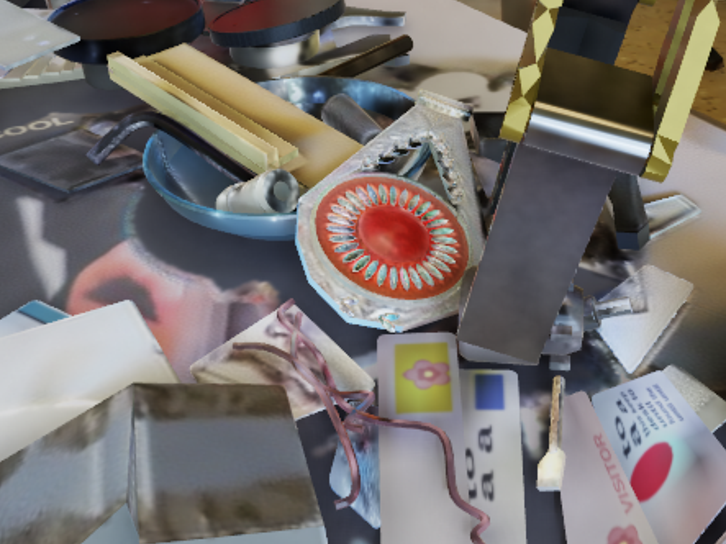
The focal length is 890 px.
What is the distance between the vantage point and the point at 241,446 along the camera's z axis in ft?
0.715

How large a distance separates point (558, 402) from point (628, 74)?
106mm

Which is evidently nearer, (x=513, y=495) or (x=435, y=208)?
(x=513, y=495)

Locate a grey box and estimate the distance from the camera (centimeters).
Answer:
(228, 526), 19.6 centimeters

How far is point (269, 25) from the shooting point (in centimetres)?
44.2

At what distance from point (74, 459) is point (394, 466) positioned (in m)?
0.080

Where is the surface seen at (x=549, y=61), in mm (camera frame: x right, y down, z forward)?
(37, -42, 172)

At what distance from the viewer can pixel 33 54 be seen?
396 mm

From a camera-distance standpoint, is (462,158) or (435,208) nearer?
(435,208)

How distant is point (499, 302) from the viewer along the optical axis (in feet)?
0.708

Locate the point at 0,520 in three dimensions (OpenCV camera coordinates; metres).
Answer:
(-0.082, 0.056, 0.208)

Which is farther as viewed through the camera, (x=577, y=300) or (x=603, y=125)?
(x=577, y=300)

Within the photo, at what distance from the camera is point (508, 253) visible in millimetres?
205

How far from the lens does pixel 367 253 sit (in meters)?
0.290

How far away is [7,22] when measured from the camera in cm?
42.2

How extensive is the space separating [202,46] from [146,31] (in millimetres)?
65

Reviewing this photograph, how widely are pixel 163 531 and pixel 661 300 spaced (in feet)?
0.568

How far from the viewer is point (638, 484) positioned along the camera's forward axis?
22.8 cm
